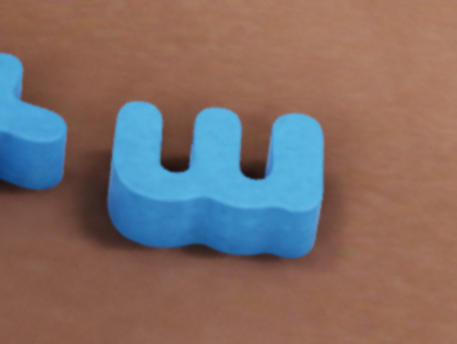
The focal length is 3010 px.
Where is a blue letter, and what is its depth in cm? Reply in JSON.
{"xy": [258, 221], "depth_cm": 50.0}
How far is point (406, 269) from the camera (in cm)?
50.8
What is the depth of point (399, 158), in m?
0.527
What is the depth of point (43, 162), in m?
0.505
